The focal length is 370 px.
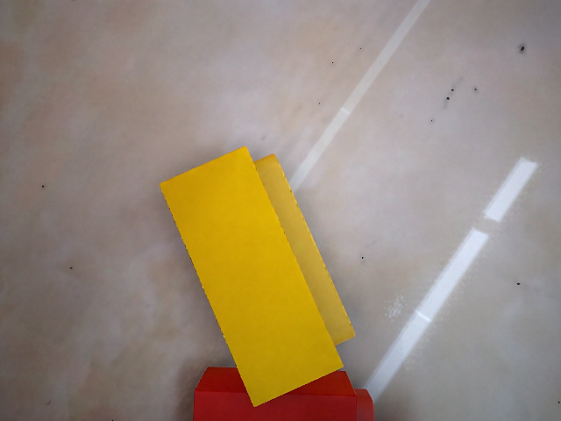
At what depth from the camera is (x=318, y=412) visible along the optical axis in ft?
0.288

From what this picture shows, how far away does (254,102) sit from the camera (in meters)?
0.108

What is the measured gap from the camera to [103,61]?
0.110 meters

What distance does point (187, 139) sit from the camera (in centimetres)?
10.8

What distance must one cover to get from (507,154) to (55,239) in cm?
13.1

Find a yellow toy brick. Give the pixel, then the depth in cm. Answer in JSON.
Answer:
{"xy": [245, 263], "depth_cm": 7.4}

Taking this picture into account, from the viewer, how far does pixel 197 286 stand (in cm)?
10.6

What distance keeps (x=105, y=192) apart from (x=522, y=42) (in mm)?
128

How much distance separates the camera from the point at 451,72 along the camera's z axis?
10.8cm

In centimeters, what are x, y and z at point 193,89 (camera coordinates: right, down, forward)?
(-2.5, -3.5, 10.9)

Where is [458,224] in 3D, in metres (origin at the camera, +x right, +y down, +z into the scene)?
(0.051, 0.004, 0.106)

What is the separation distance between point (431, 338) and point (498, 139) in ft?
0.196

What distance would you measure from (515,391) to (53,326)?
13.0 centimetres

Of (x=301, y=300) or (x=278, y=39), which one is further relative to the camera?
(x=278, y=39)

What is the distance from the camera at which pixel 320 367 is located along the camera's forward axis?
0.073 m

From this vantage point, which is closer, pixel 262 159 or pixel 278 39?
pixel 262 159

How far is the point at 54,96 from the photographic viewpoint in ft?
0.358
